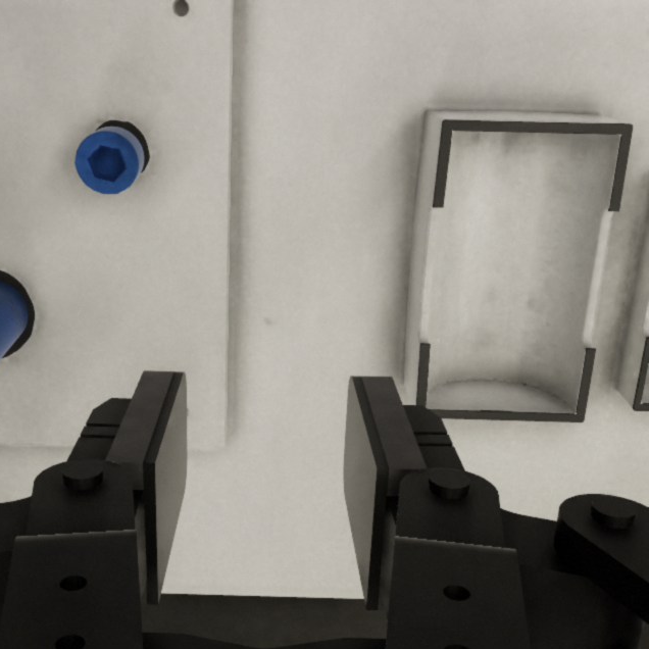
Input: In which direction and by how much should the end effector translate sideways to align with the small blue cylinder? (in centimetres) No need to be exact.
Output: Left 3 centimeters
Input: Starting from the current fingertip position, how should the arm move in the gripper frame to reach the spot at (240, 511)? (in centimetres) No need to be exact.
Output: Left 1 centimeter; down 6 centimeters; forward 8 centimeters
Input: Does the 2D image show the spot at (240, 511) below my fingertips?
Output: Yes
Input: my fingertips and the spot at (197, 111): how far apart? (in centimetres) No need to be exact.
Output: 8 centimeters
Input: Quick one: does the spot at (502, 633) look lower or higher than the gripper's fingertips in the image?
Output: Lower
